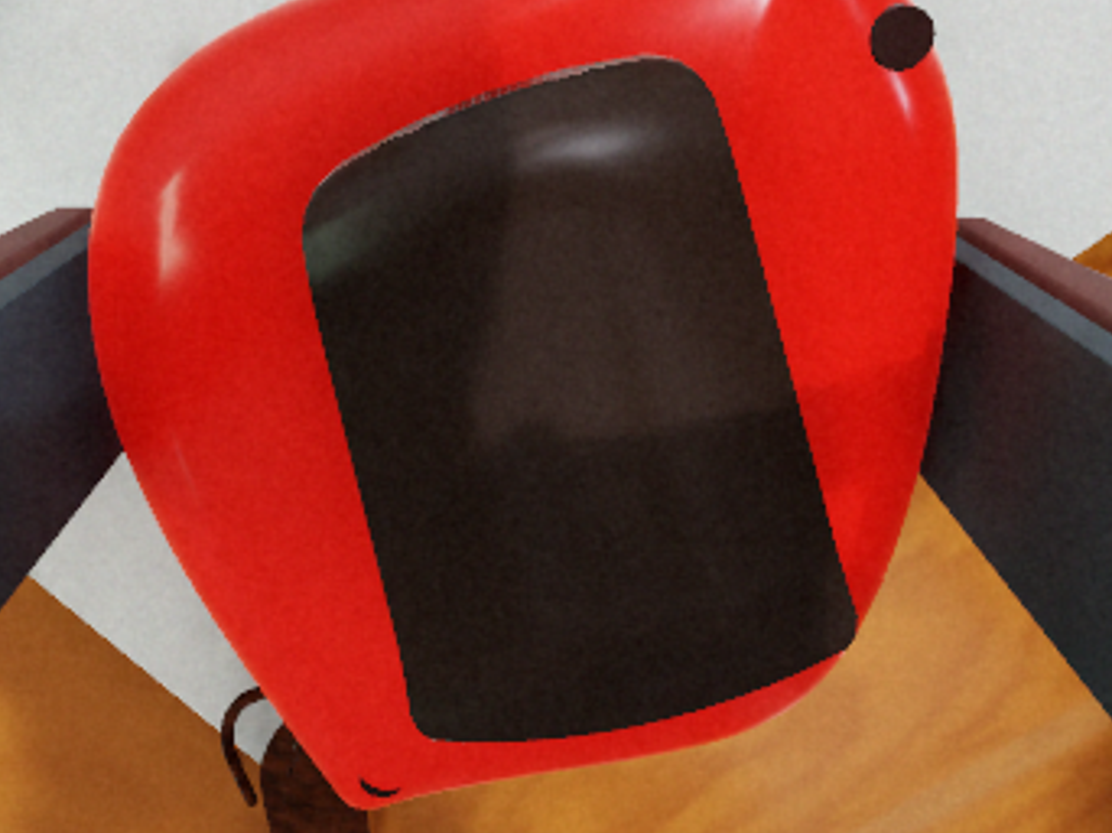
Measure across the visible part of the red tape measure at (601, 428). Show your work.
Physical span ≈ 6.6 cm
Edges: (156, 517), (939, 361)
Span in pixels = √((939 − 156)² + (517 − 361)²) = 798 px
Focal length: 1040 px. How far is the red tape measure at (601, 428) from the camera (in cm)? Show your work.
Distance from the camera = focal length × physical span ÷ span in pixels = 1040 × 6.6 ÷ 798 = 8.6 cm
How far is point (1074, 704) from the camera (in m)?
0.177
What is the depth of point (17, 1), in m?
0.113
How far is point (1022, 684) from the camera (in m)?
0.175
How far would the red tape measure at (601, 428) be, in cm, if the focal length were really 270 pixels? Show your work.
Distance from the camera = focal length × physical span ÷ span in pixels = 270 × 6.6 ÷ 798 = 2.2 cm
